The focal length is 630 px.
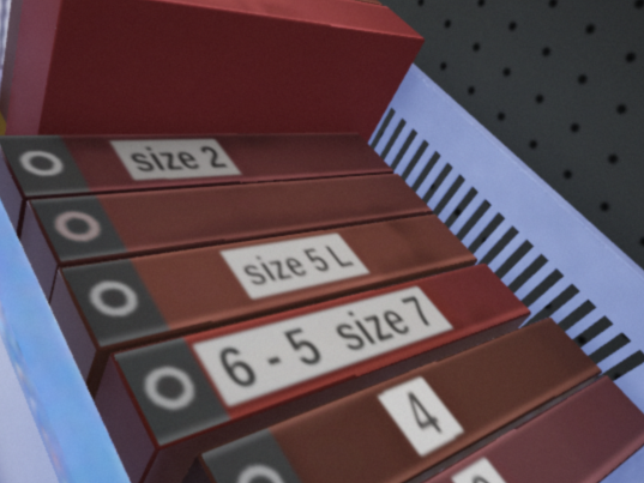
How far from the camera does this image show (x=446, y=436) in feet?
0.627

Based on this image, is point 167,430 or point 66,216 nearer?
point 167,430

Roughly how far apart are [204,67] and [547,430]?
17.9cm

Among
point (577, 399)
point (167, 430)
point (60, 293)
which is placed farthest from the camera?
point (577, 399)

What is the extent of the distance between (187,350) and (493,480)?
0.098 metres

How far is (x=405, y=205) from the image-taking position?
0.286 meters

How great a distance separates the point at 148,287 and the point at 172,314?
12 millimetres

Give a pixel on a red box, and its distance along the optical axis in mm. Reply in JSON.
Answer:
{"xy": [322, 48], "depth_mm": 265}

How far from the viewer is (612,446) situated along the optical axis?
22.1cm

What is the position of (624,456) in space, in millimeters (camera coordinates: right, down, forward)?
(105, 75, 220)

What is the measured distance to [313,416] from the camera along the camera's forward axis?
0.575 feet

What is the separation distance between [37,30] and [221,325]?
0.378 ft

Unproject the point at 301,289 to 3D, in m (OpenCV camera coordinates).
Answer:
(-0.007, 0.016, 0.213)

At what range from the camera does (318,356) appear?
0.193 meters

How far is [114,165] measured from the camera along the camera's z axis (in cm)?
21.9

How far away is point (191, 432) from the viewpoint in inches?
6.11

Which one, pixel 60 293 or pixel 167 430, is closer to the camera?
pixel 167 430

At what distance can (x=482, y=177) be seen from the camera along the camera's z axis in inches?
11.77
